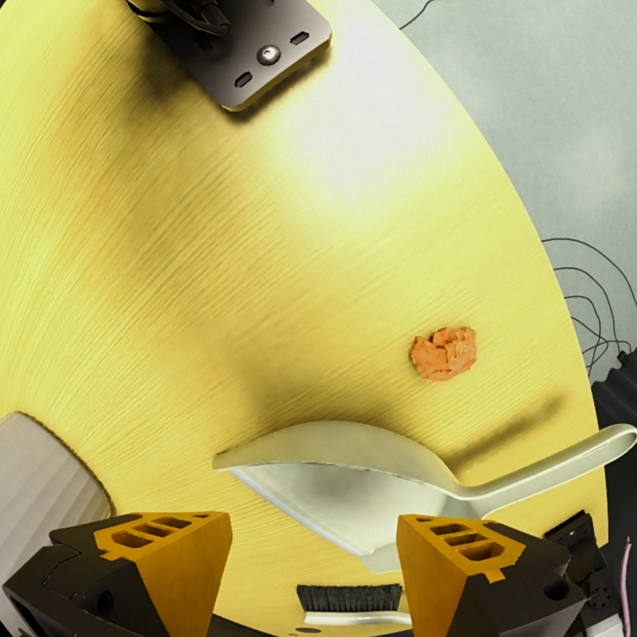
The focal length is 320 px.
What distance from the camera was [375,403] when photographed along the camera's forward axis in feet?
0.707

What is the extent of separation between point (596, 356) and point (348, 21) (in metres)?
1.455

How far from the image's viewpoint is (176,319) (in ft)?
0.663

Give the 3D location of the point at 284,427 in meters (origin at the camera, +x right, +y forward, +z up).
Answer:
(-0.026, 0.229, -0.080)

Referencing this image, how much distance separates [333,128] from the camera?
0.152 m

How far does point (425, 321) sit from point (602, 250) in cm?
116.7

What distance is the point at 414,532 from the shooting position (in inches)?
3.21

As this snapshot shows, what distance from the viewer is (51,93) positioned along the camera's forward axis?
0.466 ft

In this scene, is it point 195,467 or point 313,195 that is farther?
point 195,467

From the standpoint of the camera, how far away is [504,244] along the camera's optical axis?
16.8cm

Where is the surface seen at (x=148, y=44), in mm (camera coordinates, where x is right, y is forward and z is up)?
(-112, 132, 172)

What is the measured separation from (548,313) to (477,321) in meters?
0.056

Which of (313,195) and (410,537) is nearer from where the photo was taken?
(410,537)

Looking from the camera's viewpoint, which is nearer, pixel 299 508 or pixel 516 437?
pixel 516 437

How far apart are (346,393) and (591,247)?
114.2 centimetres

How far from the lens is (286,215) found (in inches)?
6.78

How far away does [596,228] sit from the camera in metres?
0.796
